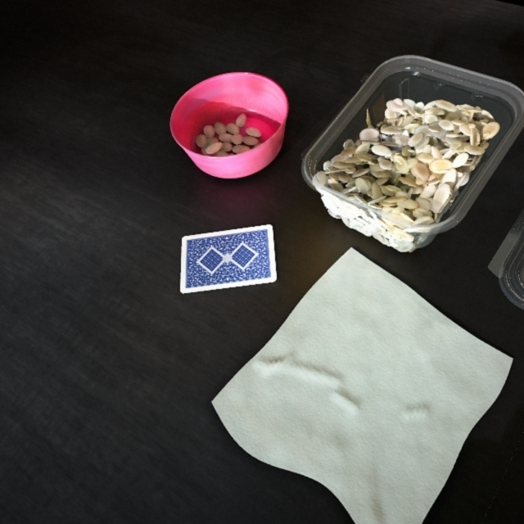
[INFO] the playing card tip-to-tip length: 88 mm
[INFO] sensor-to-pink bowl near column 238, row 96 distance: 590 mm
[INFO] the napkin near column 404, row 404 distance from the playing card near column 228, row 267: 192 mm
